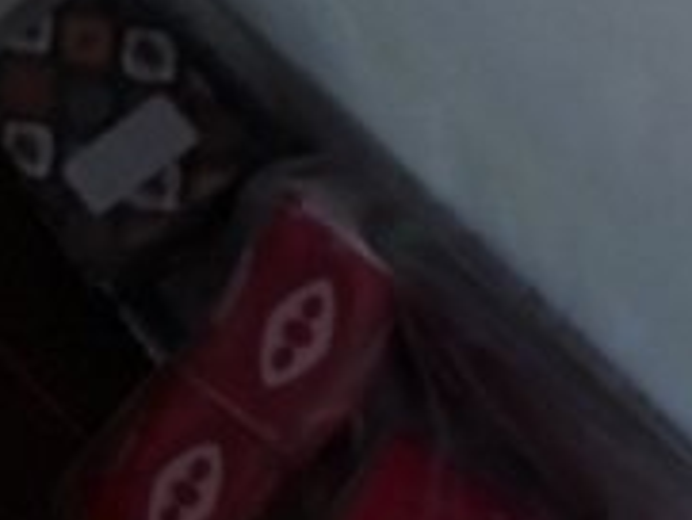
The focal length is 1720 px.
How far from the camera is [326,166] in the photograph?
34.83 inches

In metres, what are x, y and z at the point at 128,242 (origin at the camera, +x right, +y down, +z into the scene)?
(-0.121, -0.010, 0.956)

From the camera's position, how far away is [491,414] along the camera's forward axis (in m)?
0.833

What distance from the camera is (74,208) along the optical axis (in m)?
0.959

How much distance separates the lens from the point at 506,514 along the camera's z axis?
33.06 inches

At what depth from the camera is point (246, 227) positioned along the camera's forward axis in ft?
2.923

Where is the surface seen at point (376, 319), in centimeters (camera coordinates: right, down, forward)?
(1.5, 2.9, 83.1)

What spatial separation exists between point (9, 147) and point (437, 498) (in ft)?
1.078

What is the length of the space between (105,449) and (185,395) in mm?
50

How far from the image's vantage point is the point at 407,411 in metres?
0.864

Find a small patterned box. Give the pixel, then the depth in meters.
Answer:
(128,166), 0.968 meters

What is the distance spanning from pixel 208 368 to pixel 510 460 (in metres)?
0.155

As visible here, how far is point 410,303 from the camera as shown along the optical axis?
81.9 centimetres

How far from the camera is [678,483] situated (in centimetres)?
77.3
